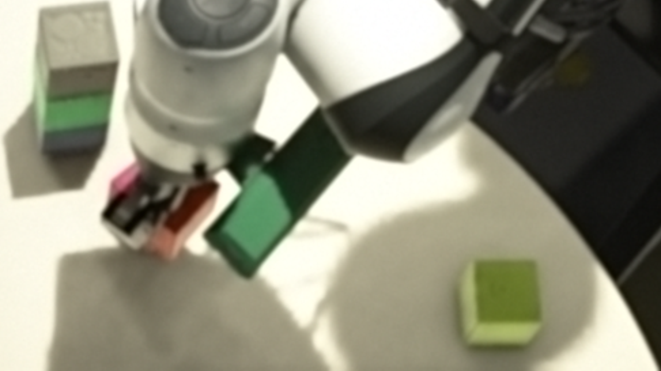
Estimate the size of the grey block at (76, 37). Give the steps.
Physical size: about 7.2 cm
Edge pixels: (72, 2), (84, 95)
Size in the image = sqrt((84 - 72)^2 + (95 - 2)^2) = 94 px
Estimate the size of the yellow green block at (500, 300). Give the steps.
Physical size: about 7.0 cm
Edge pixels: (500, 259), (500, 343)
Size in the image = 343 - 259 = 84 px
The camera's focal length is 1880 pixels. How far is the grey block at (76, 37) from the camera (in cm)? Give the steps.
Depth = focal length * physical size / size in the image = 1880 * 7.2 / 94 = 144.0 cm
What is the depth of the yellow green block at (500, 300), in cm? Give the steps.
Depth = focal length * physical size / size in the image = 1880 * 7.0 / 84 = 156.7 cm
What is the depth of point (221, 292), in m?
1.464
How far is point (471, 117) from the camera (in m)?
2.128
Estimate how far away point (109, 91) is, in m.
1.407
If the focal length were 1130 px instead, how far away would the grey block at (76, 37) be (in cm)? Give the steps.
Depth = focal length * physical size / size in the image = 1130 * 7.2 / 94 = 86.6 cm
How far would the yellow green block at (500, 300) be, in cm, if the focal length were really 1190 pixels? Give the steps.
Depth = focal length * physical size / size in the image = 1190 * 7.0 / 84 = 99.2 cm
